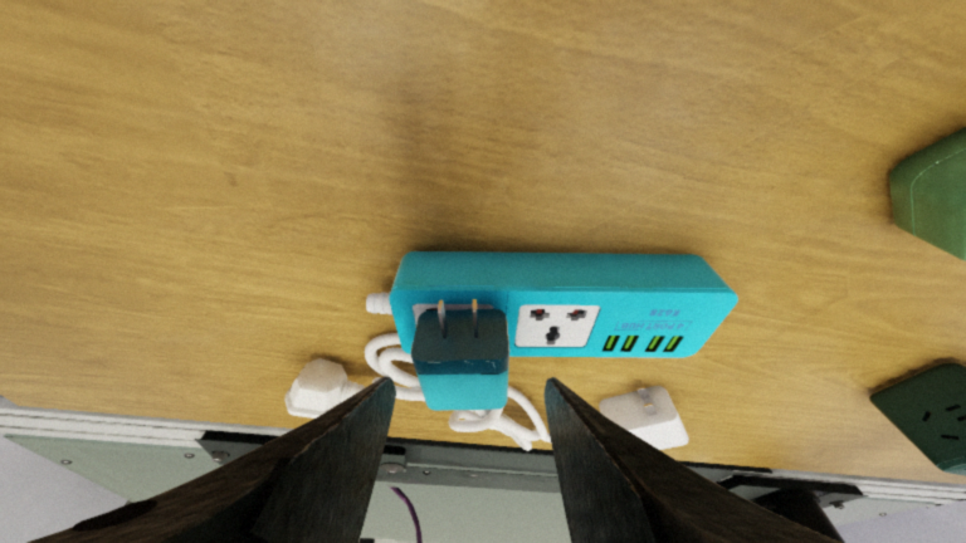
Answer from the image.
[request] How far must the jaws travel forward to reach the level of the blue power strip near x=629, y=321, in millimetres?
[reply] Approx. 32 mm.
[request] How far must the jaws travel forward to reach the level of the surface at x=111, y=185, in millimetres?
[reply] Approx. 61 mm.
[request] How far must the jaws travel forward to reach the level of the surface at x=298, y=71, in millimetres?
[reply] Approx. 61 mm.
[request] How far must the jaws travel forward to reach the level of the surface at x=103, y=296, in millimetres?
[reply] Approx. 62 mm.
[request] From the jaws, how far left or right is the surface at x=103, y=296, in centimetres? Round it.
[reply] 21 cm to the left.
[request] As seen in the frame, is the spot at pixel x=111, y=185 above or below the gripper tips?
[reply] Above.
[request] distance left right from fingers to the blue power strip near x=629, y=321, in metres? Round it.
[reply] 0.07 m to the right.
